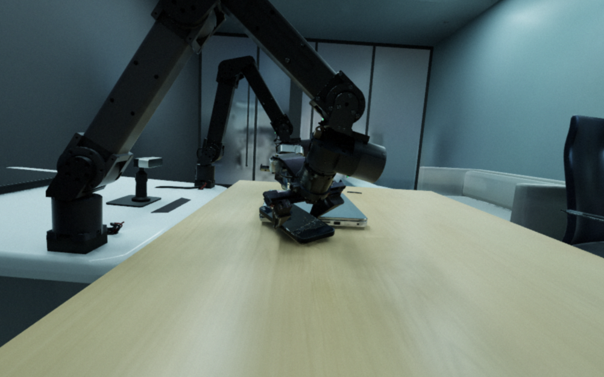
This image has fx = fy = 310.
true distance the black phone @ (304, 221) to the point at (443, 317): 31.1 cm
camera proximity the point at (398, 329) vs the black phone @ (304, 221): The point at (398, 329)
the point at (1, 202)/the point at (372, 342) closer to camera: The point at (372, 342)
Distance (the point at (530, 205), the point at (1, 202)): 240.3 cm
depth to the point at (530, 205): 192.9 cm
